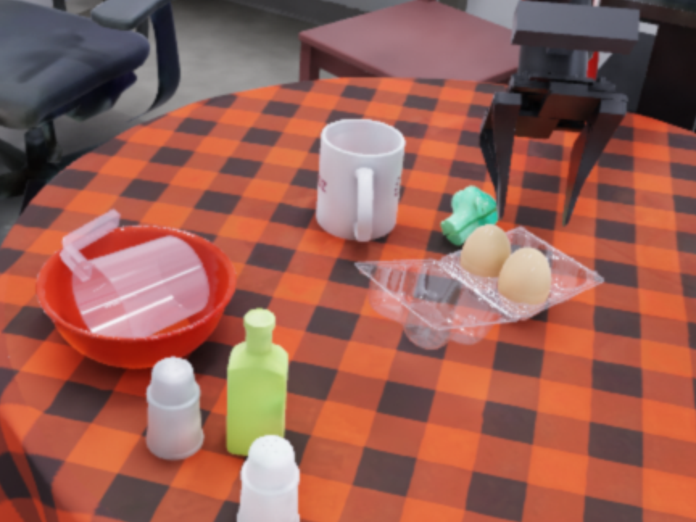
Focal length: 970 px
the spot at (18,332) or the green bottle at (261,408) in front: The green bottle at (261,408)
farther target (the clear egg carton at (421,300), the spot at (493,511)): The clear egg carton at (421,300)
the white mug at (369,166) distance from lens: 92.4 cm
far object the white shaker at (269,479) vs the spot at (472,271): The spot at (472,271)
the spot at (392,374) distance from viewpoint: 80.8 cm
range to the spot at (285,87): 126.9 cm
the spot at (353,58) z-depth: 211.4 cm
